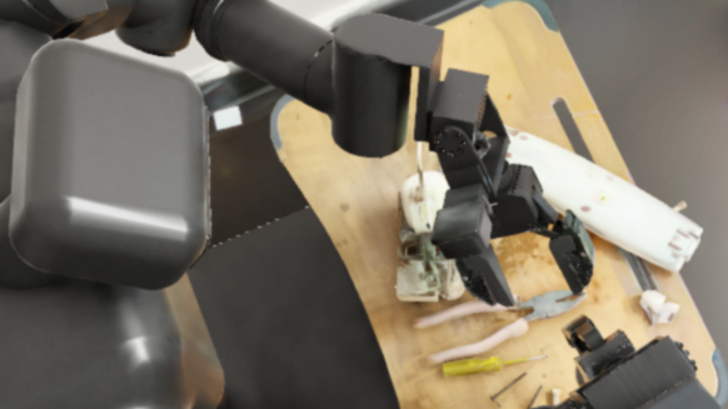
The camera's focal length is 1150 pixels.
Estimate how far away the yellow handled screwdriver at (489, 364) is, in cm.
135.4
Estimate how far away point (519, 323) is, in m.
1.36
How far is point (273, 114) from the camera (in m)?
1.45
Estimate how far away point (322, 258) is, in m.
1.68
